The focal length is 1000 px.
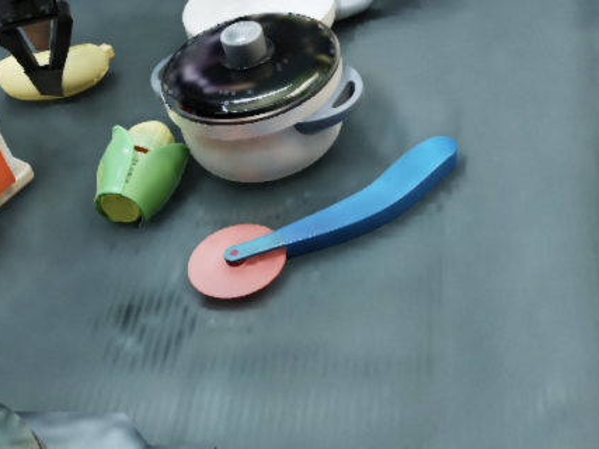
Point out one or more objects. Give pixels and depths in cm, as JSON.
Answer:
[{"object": "toy pizza cutter", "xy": [254, 256], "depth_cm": 58.3}, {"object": "toy pot", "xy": [223, 146], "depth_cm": 61.5}, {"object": "toy lid", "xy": [275, 47], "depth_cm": 62.7}, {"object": "toy corn cob", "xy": [139, 176], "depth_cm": 62.1}]

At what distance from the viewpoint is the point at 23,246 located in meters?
0.644

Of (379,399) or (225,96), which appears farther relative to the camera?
(225,96)

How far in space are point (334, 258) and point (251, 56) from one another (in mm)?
137

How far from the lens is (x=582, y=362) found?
0.495 metres

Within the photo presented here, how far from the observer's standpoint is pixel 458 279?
55.0 centimetres

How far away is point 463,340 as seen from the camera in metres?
0.519

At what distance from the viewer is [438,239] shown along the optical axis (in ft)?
1.886

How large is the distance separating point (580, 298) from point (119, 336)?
25.6 cm

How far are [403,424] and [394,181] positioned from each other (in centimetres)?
16.4

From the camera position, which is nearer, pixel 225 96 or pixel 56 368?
pixel 56 368

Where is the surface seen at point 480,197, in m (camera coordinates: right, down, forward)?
(0.108, -0.016, 0.593)

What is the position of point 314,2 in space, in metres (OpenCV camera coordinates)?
(0.012, -0.172, 0.769)

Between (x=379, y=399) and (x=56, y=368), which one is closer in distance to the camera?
(x=379, y=399)

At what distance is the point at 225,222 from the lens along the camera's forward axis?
24.47 inches

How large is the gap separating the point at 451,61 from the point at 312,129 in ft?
0.475

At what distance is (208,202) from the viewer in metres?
0.638

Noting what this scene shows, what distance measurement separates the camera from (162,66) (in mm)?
674
